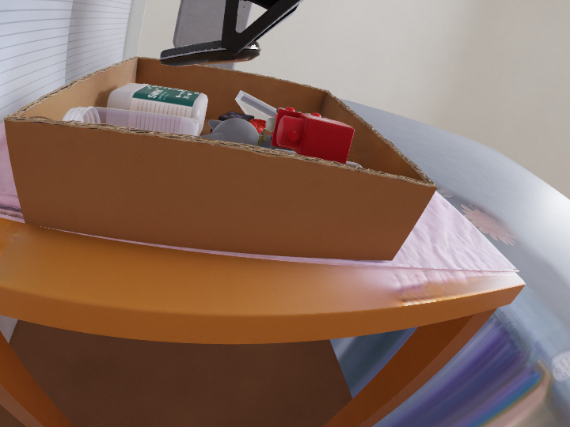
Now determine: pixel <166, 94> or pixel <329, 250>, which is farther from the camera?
Pixel <166, 94>
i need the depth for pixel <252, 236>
172 mm
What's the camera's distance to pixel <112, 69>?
233 mm
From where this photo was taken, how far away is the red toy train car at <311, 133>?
194 mm
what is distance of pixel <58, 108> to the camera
154 mm
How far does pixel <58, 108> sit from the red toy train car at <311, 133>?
172 mm
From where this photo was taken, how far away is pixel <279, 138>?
200 mm
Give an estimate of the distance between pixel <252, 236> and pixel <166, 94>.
155 mm
